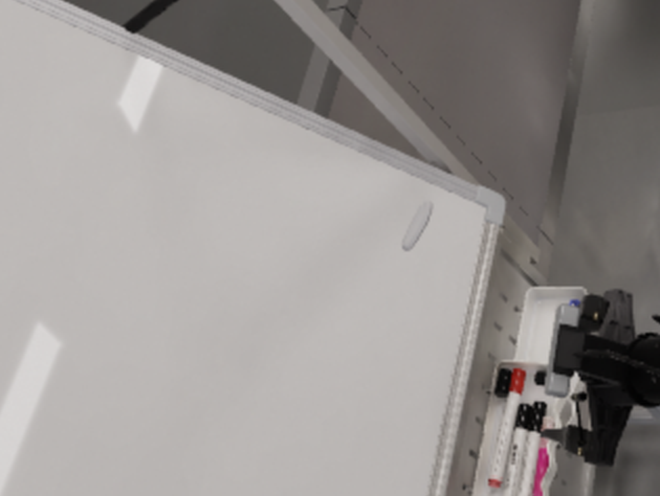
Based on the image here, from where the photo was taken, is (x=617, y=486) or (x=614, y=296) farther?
(x=617, y=486)

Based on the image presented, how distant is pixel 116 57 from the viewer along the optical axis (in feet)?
3.50

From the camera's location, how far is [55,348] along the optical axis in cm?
96.5

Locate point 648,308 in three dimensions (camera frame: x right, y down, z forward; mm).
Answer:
(594, 114, 1921)

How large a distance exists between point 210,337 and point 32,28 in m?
0.34

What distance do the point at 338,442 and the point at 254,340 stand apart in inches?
5.08

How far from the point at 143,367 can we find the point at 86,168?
0.641 feet

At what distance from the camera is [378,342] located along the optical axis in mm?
1085

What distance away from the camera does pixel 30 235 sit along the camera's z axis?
985 mm

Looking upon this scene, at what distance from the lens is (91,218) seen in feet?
3.31

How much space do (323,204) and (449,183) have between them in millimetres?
156

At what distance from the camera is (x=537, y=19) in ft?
6.94

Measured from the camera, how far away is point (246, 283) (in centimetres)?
104.9

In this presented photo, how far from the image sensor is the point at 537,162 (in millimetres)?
2077

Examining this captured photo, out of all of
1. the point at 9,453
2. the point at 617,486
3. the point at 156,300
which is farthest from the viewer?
the point at 617,486

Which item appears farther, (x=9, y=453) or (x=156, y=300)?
(x=156, y=300)

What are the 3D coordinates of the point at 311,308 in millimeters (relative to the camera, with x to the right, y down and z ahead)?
(-18, 61, 1067)

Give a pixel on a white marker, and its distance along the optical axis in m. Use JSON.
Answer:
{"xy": [516, 463], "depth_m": 1.186}
